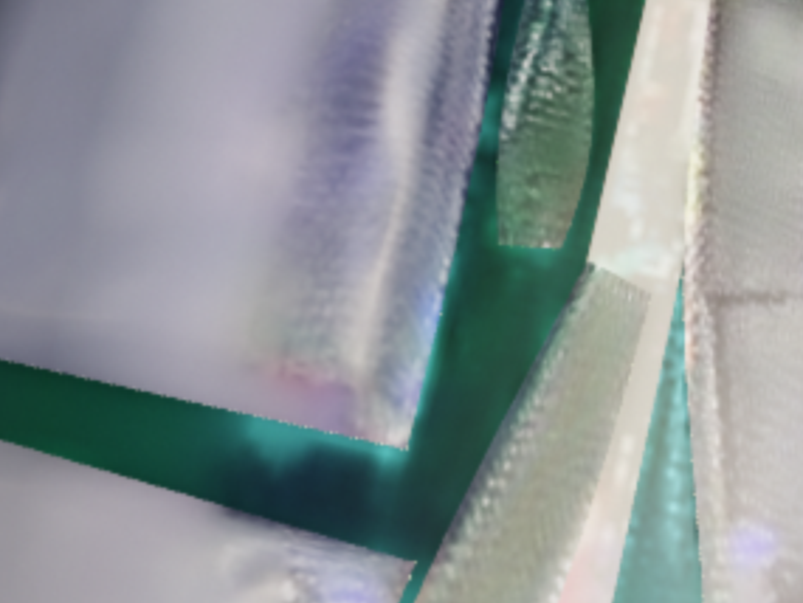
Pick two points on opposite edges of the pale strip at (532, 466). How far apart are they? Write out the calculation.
True size ≈ 5.2 cm
Edges: (490, 447), (594, 495)
Size in the image = √((594 - 490)² + (495 - 447)²) = 115 px
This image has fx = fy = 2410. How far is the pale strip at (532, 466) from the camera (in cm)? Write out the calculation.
Depth = focal length · true size / size in the image = 2410 · 5.2 / 115 = 109.0 cm
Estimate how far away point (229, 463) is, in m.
1.151
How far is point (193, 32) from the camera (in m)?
1.225
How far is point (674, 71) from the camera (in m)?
1.214
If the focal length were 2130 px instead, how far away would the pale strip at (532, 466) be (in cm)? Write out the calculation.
Depth = focal length · true size / size in the image = 2130 · 5.2 / 115 = 96.3 cm
